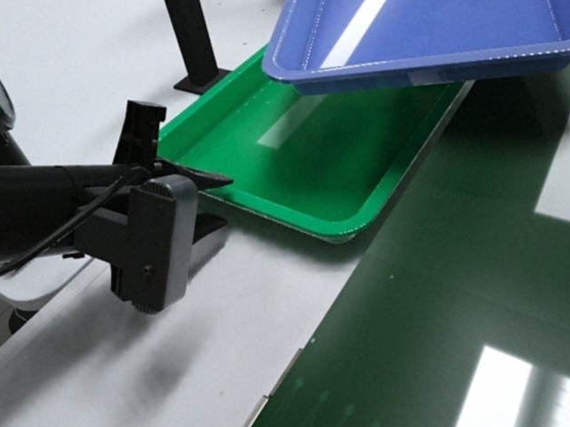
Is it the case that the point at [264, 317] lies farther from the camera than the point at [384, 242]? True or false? true
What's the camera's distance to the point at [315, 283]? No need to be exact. roughly 0.38 meters
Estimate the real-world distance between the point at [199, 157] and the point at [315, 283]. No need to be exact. roughly 0.20 meters
